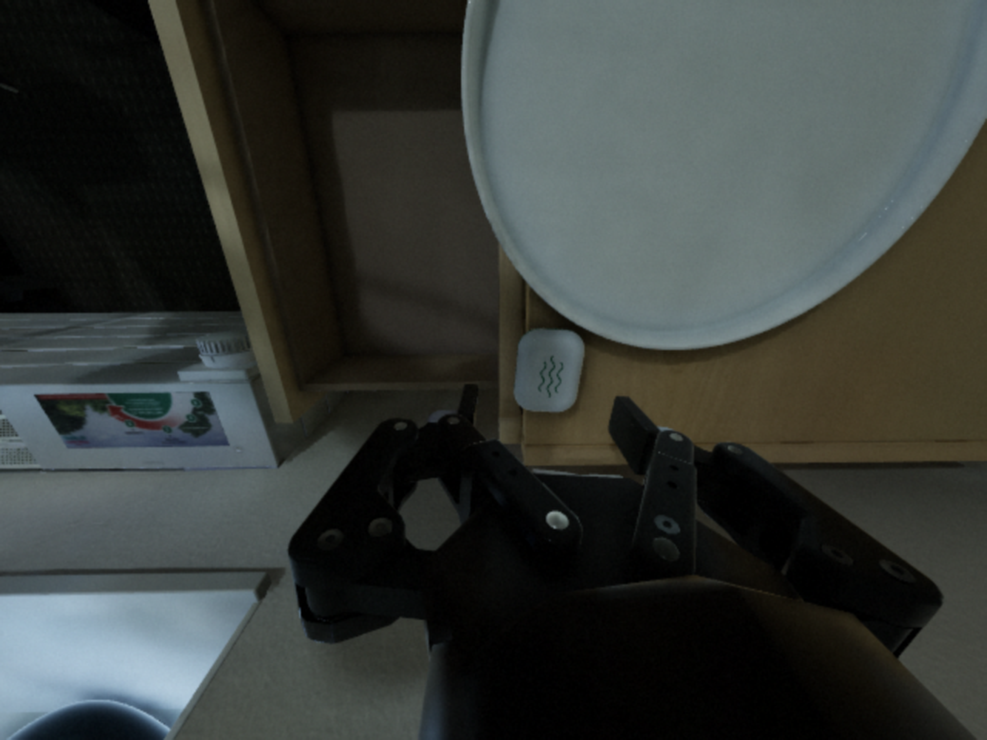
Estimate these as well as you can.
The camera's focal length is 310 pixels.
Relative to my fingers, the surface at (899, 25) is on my right.
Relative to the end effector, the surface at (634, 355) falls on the right.
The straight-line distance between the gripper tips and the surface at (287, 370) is 10 inches.
